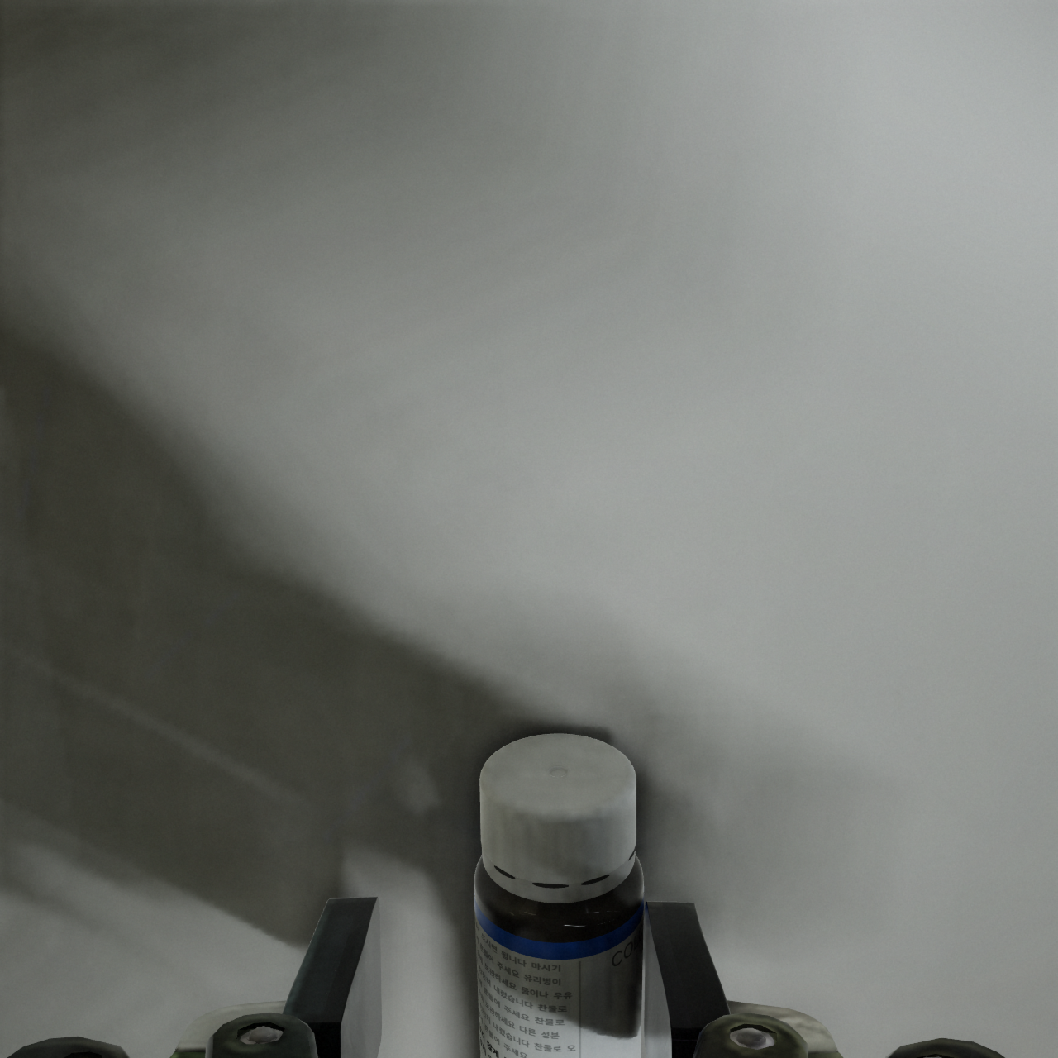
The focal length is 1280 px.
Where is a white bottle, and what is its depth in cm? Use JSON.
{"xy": [592, 937], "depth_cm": 17.0}
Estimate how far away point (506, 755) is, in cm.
17.7
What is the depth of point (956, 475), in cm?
17.0
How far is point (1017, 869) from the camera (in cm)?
19.3
